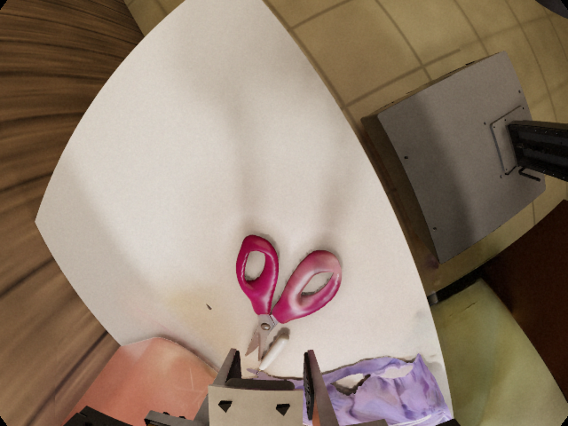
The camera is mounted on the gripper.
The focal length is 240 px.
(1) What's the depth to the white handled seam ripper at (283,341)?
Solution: 20.1 centimetres.
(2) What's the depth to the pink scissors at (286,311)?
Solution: 19.0 centimetres.
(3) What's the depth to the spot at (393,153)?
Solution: 62.9 centimetres.
